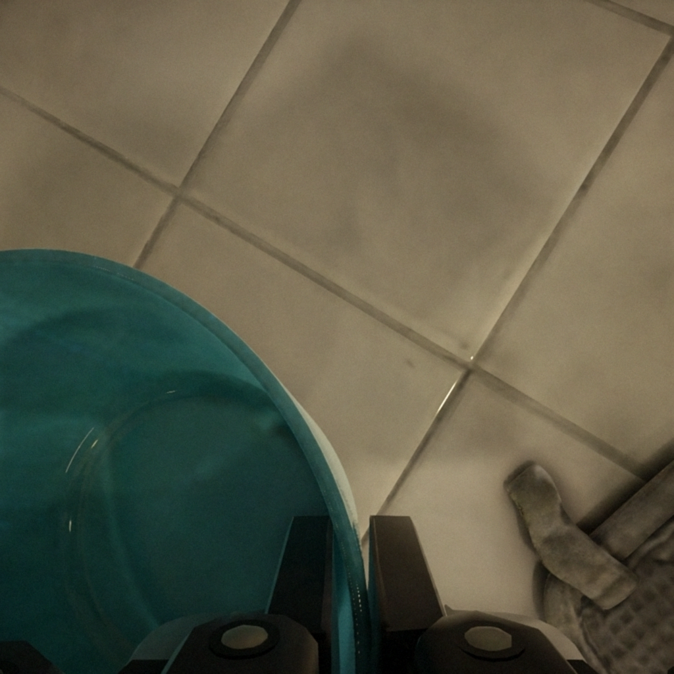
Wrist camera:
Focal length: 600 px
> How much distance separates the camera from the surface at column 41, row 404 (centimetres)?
12.3 cm
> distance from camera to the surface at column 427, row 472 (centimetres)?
17.4 cm
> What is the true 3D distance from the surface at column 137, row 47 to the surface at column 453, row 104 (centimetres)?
11.4 cm
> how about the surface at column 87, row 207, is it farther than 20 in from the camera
nope
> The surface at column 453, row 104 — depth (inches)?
7.2 in
